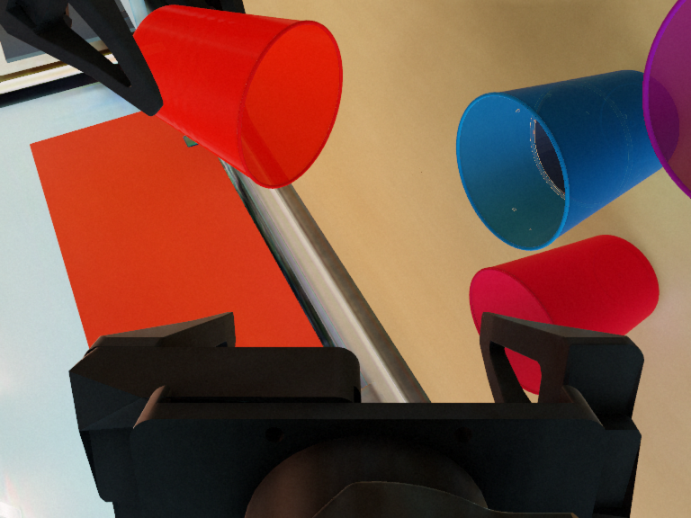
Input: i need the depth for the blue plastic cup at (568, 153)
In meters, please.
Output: About 0.22 meters.
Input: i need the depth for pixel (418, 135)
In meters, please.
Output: About 0.48 meters.
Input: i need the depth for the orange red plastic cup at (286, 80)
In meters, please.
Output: About 0.29 meters.
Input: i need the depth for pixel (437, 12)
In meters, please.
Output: About 0.39 meters.
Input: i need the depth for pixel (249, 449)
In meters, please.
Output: About 0.12 meters.
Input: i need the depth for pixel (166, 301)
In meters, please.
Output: About 0.84 meters.
